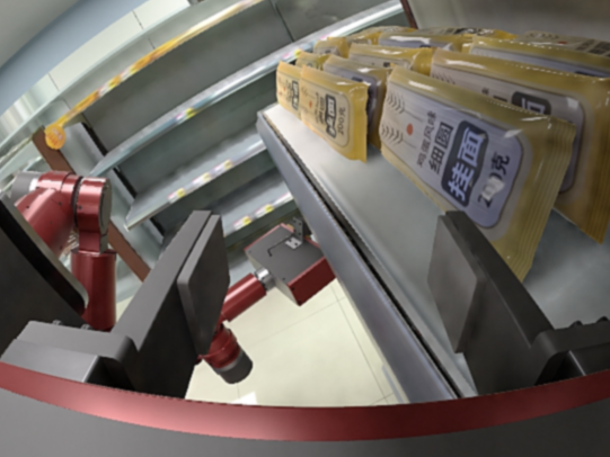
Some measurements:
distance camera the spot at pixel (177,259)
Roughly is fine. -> 4 in.
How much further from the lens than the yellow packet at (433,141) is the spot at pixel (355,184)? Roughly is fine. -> 4 in.
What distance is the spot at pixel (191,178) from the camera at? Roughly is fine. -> 68 in.
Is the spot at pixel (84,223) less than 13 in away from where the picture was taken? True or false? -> False.
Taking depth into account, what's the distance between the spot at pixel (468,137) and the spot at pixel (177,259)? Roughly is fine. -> 7 in.
